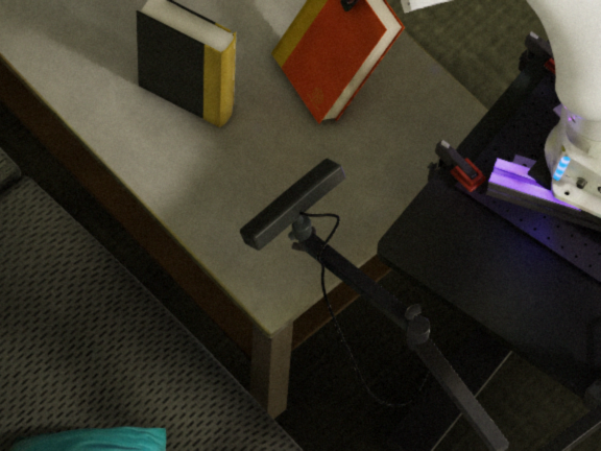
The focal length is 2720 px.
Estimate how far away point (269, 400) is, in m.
4.716
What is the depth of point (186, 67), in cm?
445.8
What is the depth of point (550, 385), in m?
4.849
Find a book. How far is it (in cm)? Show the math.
Location: (181, 42)
Edges: (136, 34), (234, 83)
Apparent size = sqrt((234 - 136)^2 + (83 - 34)^2) = 110 px
Physical size: about 18.0 cm
Distance from the camera = focal length * physical size / apparent size = 2720 * 18.0 / 110 = 445.1 cm
